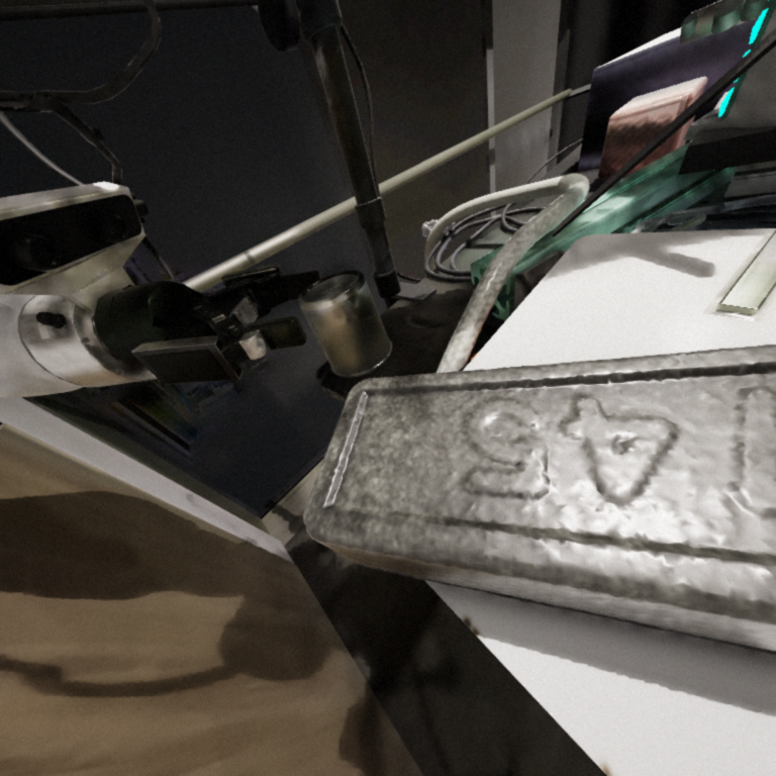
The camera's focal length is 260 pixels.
[request] Distance of the dark grey cable coil at (505, 214) relative to the dark grey oblong block at (694, 449)?
[reply] ~46.3 cm
[request] How far should the jaws open to grab the metal cup?
[reply] ~5.5 cm
[request] Before I go further, how long is the metal cup?
[reply] ~9.0 cm
